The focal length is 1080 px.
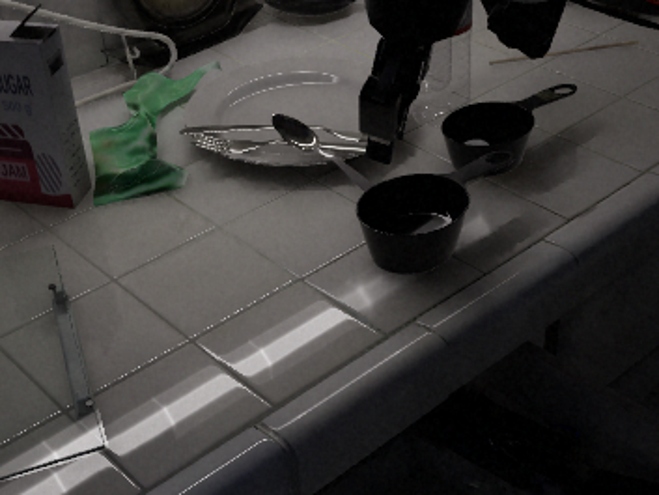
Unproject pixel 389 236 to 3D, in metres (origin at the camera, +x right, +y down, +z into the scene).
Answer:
(0.048, -0.009, 0.856)

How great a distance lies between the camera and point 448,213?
3.039 feet

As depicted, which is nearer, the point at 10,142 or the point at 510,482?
the point at 510,482

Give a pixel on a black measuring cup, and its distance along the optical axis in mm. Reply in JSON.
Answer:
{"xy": [426, 226], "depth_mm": 916}

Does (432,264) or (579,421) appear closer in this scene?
(432,264)

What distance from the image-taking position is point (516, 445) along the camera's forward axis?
0.905 m

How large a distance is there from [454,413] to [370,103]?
354 mm

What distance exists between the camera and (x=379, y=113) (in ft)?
2.486

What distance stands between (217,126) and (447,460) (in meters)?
0.395

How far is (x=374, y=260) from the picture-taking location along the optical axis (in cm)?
89.9

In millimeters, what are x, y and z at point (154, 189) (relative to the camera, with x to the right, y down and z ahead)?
(-165, -54, 1015)

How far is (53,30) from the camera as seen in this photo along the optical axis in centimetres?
92.9

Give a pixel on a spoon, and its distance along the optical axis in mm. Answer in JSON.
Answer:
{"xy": [299, 135], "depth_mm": 1021}

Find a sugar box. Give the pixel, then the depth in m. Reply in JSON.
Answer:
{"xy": [36, 159], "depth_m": 0.980}

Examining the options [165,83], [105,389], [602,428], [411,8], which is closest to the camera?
[411,8]

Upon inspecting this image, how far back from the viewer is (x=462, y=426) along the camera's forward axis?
0.968 m

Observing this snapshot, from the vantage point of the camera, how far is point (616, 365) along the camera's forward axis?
3.492 ft

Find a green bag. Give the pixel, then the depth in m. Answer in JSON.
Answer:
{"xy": [144, 172], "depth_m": 1.025}

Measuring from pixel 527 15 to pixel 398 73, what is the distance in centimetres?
11.6

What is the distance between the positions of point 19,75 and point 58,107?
0.043 m

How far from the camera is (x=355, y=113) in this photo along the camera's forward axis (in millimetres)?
1116
